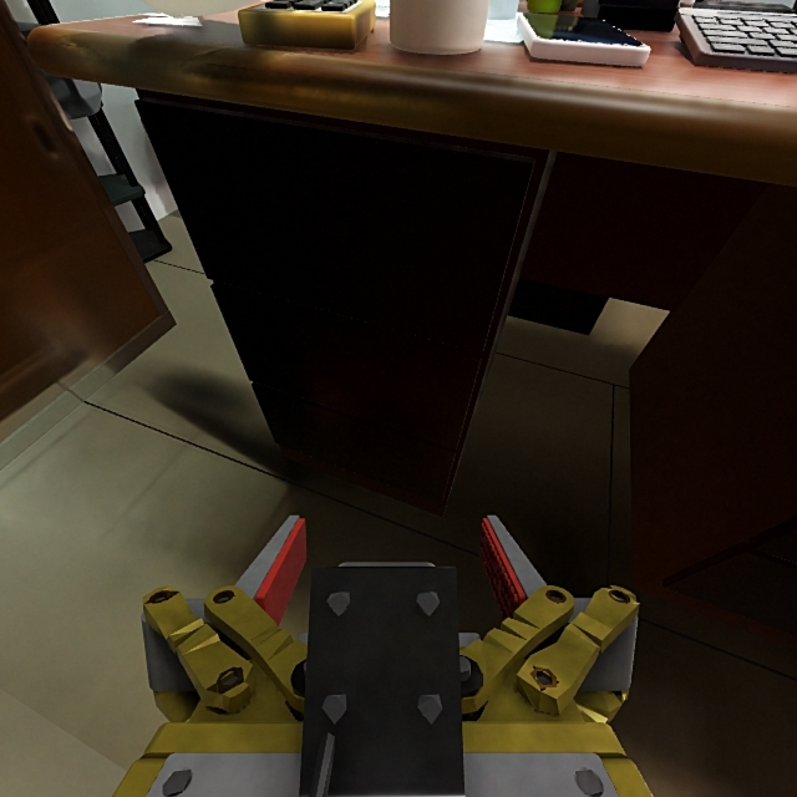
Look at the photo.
Distance from the jaw tips to the smartphone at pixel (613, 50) along the approach axis?
10 centimeters.
lateral offset of the smartphone from the gripper fingers?
15 centimeters right.
Up-down offset from the TCP line to the smartphone, per the wrist camera?
28 centimeters up.
From the hand camera, give the spot at pixel (457, 37)'s vertical offset from the gripper centerline.
30 centimeters up.
You're trying to reach the spot at pixel (788, 67). Move left or right?
Right.
What's the fingertip-to-target distance if the target is the spot at pixel (631, 65)?
34 centimeters.
The spot at pixel (457, 37): still ahead of the fingertips after they advance 6 centimeters in the direction they face? Answer yes or no.
Yes.
Operator check: the spot at pixel (457, 37) left or right of TCP?
Right.
